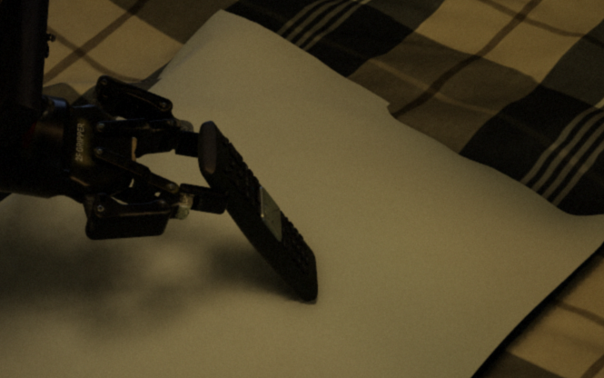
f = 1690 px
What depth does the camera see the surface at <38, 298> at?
I'd estimate 1.35 meters.
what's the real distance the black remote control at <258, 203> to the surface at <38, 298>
Straight line: 0.20 meters.
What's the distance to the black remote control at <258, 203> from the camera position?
About 1.28 meters.
